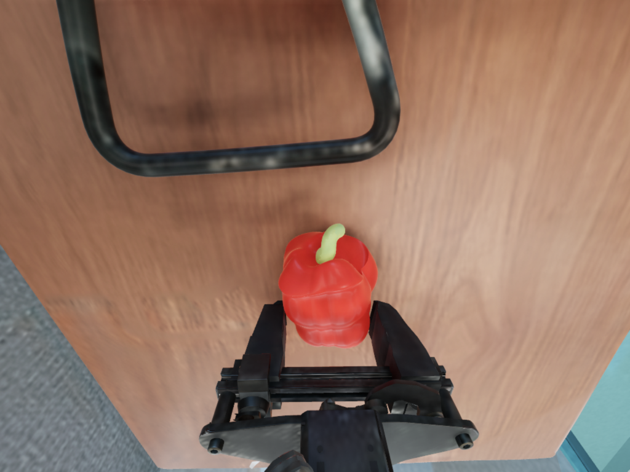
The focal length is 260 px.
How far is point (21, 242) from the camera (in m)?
0.151
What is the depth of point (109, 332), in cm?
18.3
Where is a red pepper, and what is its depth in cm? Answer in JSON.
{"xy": [331, 279], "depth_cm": 10.6}
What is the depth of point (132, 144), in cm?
12.7
